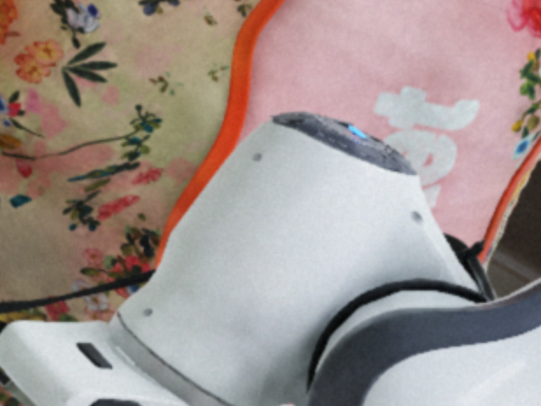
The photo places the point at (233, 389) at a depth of 1.8 metres.
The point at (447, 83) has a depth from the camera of 2.1 metres.
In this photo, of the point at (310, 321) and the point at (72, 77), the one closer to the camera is the point at (310, 321).
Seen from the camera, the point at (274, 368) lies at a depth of 1.8 metres.
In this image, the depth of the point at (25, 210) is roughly 2.1 metres.
